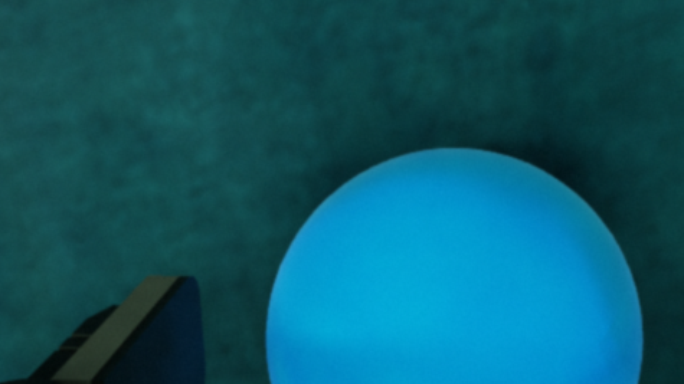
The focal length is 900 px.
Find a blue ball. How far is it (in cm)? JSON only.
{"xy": [426, 318], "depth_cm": 12.1}
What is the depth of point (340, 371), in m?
0.12
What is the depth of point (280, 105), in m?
0.17
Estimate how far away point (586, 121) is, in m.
0.17
